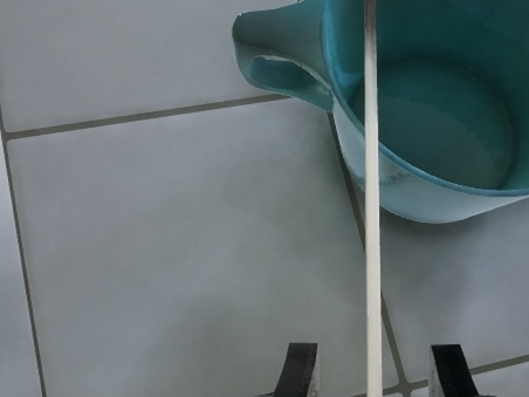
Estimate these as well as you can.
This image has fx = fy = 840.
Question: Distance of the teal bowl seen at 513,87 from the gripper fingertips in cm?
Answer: Approximately 14.6 centimeters

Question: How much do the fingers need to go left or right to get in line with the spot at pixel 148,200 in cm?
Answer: Left by 7.3 centimeters

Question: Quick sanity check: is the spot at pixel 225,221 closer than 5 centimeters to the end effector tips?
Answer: No

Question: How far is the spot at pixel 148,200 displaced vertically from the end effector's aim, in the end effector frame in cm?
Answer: Up by 2.8 centimeters

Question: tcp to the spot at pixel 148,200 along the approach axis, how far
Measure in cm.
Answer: Approximately 8.7 centimeters

